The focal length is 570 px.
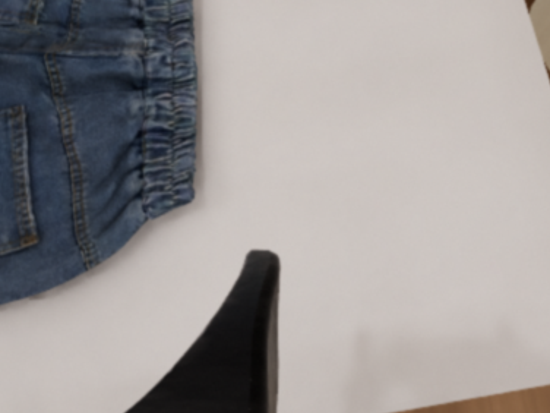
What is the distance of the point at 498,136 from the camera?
0.452 m

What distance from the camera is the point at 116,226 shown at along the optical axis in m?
0.427

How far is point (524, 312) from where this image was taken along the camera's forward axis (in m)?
0.421

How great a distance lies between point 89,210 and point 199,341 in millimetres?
380

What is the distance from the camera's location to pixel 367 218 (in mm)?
443

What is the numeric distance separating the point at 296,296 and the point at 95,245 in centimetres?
15.3

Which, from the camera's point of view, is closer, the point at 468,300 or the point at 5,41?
the point at 468,300

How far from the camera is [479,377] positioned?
1.353 feet

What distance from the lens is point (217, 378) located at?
7.4cm

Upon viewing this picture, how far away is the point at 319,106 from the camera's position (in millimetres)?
467

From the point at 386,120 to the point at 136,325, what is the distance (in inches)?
9.90

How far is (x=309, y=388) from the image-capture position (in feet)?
1.369

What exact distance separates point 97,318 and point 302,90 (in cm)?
24.0

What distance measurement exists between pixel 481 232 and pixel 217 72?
24.9cm

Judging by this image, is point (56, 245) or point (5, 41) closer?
point (56, 245)

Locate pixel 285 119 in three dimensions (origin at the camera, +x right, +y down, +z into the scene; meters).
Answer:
(0.009, -0.072, 0.466)

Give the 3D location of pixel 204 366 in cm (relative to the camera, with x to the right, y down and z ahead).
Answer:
(-0.9, 2.1, 7.7)

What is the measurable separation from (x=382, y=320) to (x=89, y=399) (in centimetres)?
22.0

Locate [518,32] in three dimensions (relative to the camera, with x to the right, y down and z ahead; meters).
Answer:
(0.205, -0.146, 0.472)

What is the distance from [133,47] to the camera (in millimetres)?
454
